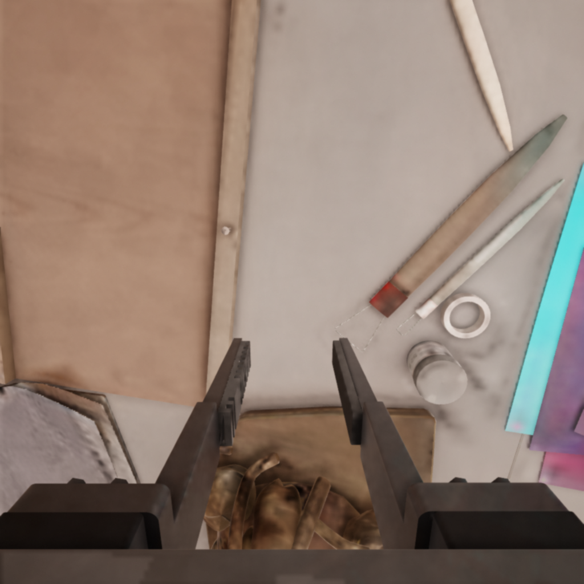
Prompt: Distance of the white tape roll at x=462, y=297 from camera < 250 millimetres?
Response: No

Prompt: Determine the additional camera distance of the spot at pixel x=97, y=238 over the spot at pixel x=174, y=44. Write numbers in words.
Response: Fifty-nine millimetres

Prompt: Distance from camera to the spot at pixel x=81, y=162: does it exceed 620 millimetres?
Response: No

